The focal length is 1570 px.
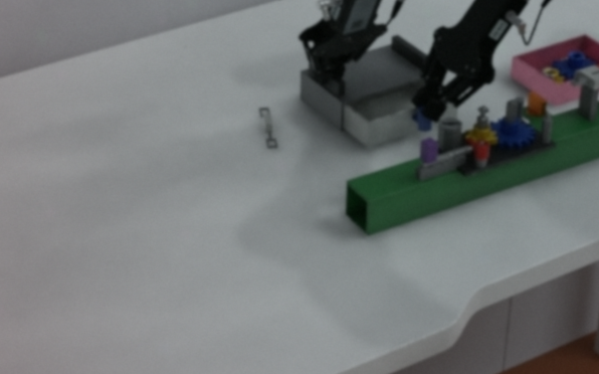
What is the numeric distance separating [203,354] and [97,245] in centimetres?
18.2

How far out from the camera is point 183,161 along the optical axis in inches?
59.49

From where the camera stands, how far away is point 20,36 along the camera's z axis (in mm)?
1640

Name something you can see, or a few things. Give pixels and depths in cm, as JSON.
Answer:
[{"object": "green beam", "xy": [575, 143], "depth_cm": 149.2}, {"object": "gear", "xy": [509, 135], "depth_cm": 145.8}]

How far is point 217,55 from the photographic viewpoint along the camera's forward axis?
169.2cm

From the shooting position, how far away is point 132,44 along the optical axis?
1.710 m

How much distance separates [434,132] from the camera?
5.126 feet

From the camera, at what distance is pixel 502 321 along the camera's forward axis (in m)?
2.347

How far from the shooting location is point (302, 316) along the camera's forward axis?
1.311m

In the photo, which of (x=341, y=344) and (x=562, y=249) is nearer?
(x=341, y=344)

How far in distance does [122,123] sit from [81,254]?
0.225 m

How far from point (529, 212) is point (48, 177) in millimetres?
452

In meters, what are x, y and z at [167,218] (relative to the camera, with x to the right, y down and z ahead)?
(-0.120, 0.029, 1.430)

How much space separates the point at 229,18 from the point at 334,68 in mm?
251

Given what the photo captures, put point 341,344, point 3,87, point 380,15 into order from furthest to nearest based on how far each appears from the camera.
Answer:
point 380,15
point 3,87
point 341,344

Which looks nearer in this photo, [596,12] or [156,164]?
[156,164]

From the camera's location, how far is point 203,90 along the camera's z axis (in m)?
1.628

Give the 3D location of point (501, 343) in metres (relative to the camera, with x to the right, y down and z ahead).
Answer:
(0.304, 0.236, 2.372)
